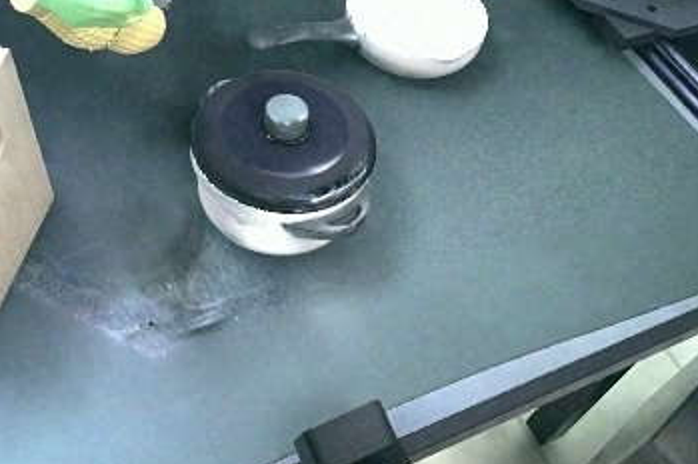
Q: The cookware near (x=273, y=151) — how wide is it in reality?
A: Approx. 11.7 centimeters
